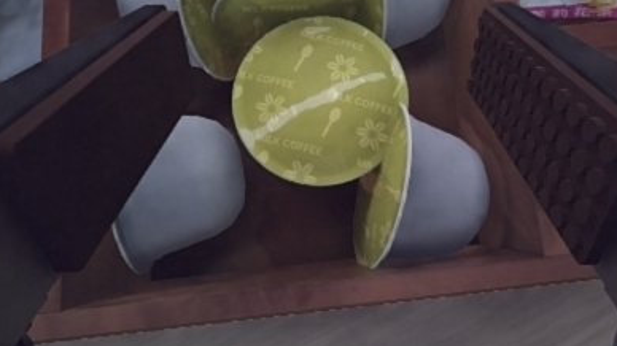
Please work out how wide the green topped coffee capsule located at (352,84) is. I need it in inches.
2.0in
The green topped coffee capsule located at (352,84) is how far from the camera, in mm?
121mm
